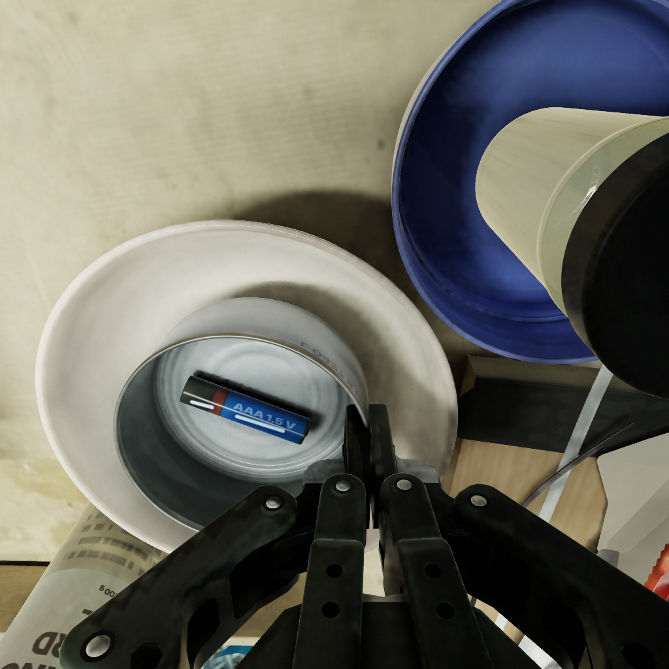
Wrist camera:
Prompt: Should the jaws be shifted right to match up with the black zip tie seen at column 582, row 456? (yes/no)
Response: yes

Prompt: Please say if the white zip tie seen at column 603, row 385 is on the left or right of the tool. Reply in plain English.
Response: Relative to the end effector, the white zip tie seen at column 603, row 385 falls on the right.

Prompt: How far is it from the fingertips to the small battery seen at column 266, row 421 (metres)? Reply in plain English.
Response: The distance from the fingertips to the small battery seen at column 266, row 421 is 0.037 m.

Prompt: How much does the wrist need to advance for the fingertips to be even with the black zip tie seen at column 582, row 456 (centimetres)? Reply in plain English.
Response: The along-axis distance from the fingertips to the black zip tie seen at column 582, row 456 works out to 1.6 cm.

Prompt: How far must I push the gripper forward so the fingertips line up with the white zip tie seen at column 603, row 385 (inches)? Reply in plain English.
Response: The axial distance from the jaws to the white zip tie seen at column 603, row 385 is 0.8 in.

